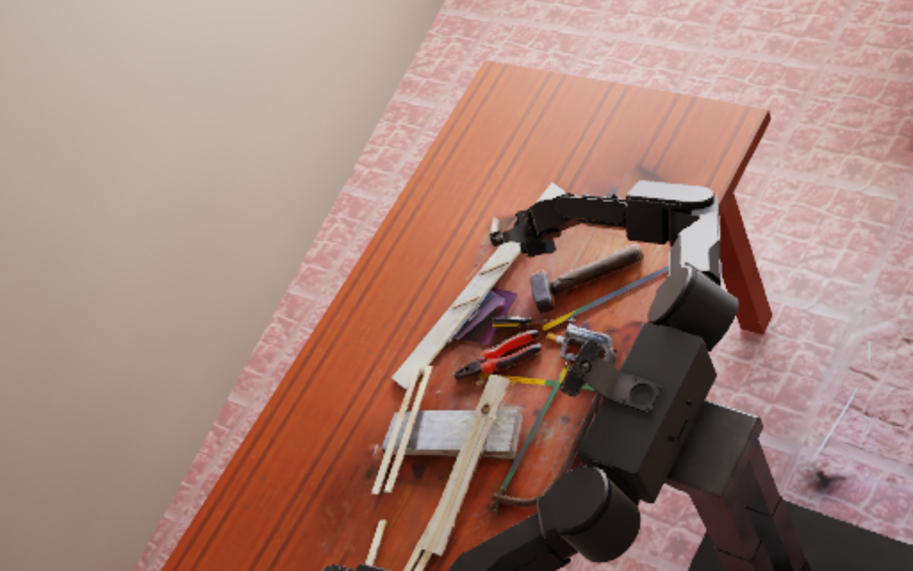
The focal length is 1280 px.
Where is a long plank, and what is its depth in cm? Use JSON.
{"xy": [403, 372], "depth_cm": 287.6}
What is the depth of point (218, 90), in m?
3.879
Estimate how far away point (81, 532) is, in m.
3.691
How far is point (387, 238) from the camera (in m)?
3.141
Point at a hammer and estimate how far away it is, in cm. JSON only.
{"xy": [623, 261], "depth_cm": 280.5}
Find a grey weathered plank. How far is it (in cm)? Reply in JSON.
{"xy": [435, 430], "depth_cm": 273.5}
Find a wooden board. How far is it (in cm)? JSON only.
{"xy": [459, 482], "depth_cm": 264.6}
